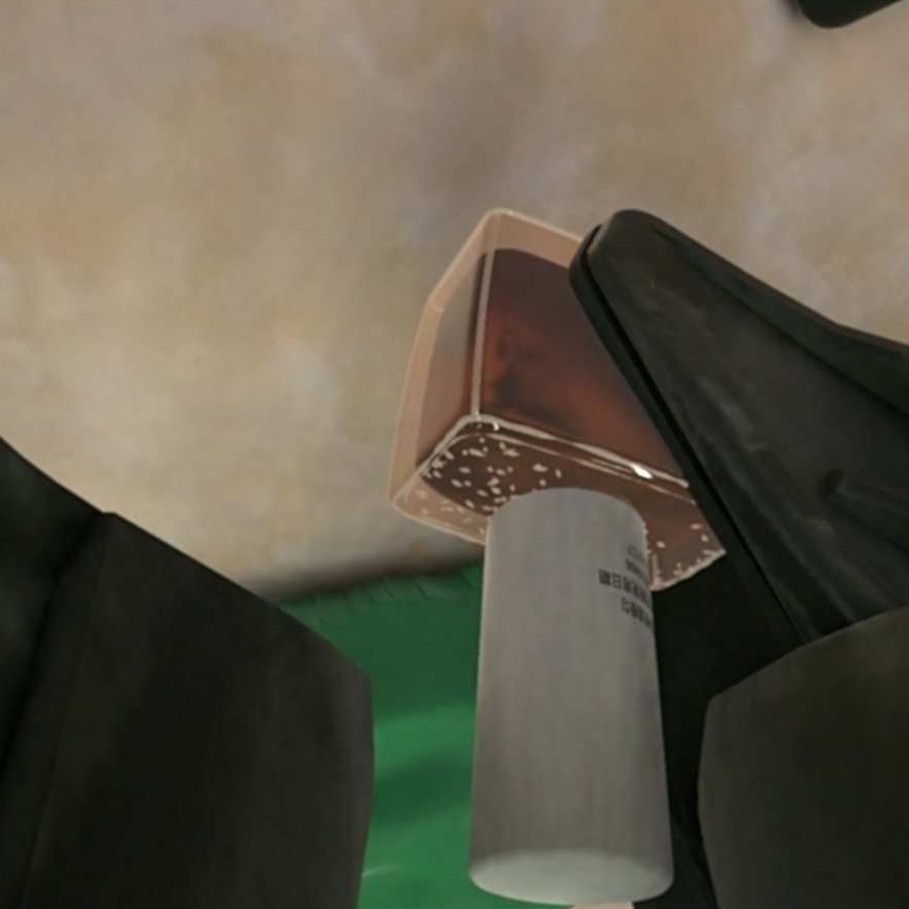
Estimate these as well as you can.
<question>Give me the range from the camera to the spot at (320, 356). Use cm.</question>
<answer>Roughly 19.2 cm.</answer>
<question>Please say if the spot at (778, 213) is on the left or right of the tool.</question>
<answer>For the spot at (778, 213), it's right.</answer>
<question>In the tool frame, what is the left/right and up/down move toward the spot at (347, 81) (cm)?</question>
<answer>3.4 cm left and 5.1 cm up, then it's aligned.</answer>
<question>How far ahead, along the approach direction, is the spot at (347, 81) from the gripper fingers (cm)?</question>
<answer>Around 12.2 cm forward.</answer>
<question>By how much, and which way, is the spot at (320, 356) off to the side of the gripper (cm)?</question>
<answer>It's 4.3 cm left.</answer>
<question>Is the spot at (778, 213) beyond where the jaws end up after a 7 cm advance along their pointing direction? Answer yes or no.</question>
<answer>yes</answer>
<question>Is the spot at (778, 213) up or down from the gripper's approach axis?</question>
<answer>For pointing at the spot at (778, 213), the required vertical shift in the gripper frame is up.</answer>
